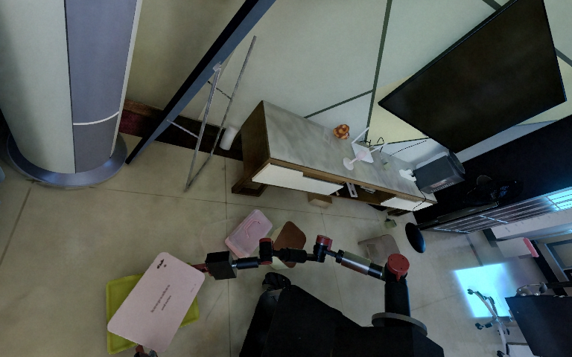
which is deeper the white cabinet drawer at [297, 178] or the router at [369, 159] The router
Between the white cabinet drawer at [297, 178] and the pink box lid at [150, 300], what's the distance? Approximately 87.4 cm
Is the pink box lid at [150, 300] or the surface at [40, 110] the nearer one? The surface at [40, 110]
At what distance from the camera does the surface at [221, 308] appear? Approximately 109.6 cm
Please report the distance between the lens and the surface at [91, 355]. Approximately 78.9 cm
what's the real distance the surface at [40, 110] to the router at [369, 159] Approximately 168.0 cm
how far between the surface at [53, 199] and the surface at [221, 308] Approximately 83.6 cm
